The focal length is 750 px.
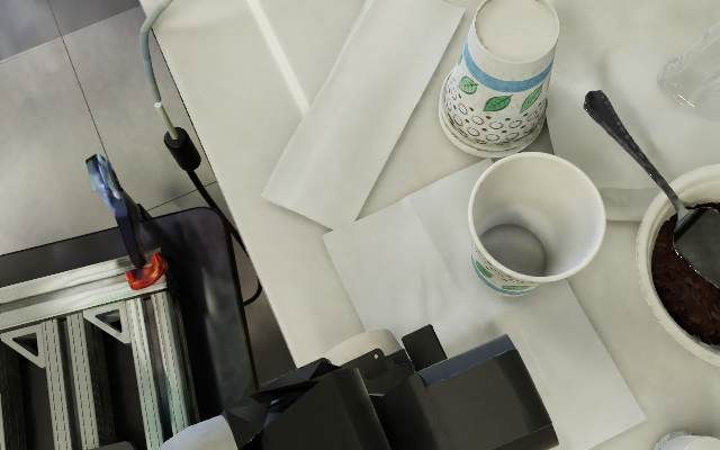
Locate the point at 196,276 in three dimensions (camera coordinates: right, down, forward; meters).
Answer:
(-0.152, 0.048, 0.698)

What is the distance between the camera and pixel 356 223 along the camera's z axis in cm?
60.6

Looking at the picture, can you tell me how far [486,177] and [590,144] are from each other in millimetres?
149

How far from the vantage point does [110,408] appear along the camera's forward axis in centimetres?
65.6

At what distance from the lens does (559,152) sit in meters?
0.60

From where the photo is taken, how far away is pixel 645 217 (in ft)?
1.79

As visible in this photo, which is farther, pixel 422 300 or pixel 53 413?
pixel 53 413

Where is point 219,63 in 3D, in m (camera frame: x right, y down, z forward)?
(-0.123, -0.142, 0.660)

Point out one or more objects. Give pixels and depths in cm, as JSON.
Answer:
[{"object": "metal serving utensil", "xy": [703, 234], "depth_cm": 56.0}, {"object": "white bowl", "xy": [645, 233], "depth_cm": 54.2}, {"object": "folded white napkin", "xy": [336, 153], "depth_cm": 62.1}, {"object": "cord", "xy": [146, 64], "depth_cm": 70.9}]

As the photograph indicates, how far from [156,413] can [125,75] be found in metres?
1.17

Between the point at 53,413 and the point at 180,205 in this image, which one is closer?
the point at 53,413

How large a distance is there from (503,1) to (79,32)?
138.3 centimetres

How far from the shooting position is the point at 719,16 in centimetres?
64.7

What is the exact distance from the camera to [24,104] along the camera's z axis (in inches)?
63.80

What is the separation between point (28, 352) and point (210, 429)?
45.0 centimetres

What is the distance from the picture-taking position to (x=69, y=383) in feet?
2.11

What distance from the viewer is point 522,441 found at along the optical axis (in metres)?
0.34

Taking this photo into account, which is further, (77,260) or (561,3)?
(77,260)
